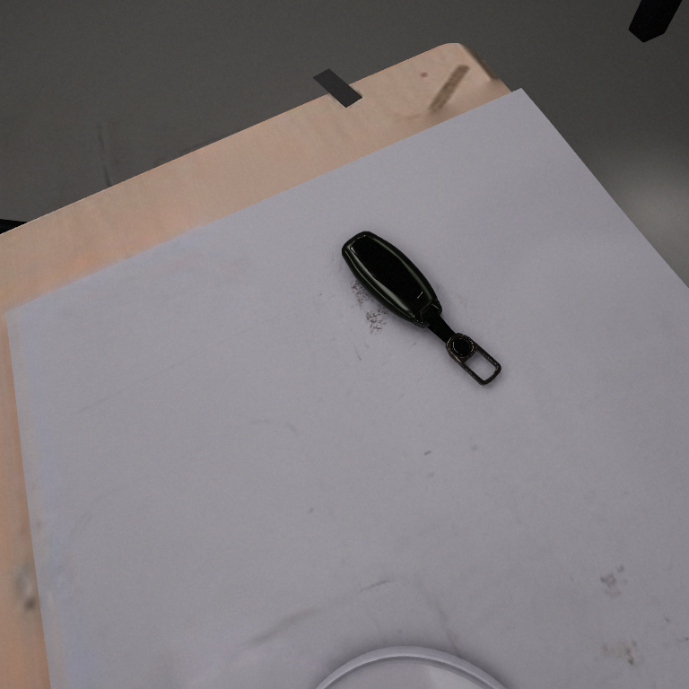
> depth of the point at 416,278
33.2 cm
> farther from camera: the dark car key fob at 405,288 than the point at 388,676?
Yes
> Is the point at 358,683 in front of the point at 466,370, as seen from the camera?
Yes
> Which is nearer to us in this shot, the point at 439,304 or the point at 416,659?
The point at 416,659
